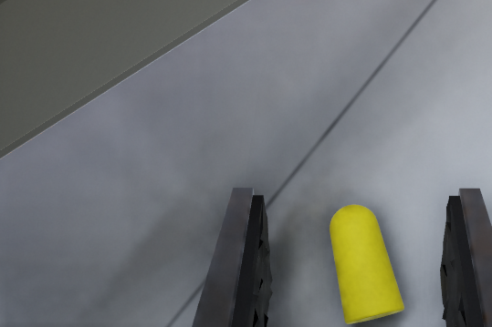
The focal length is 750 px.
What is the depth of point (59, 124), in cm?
17.4
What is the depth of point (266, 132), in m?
0.174
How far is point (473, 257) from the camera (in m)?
0.130
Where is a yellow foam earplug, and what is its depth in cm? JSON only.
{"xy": [358, 264], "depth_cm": 15.4}
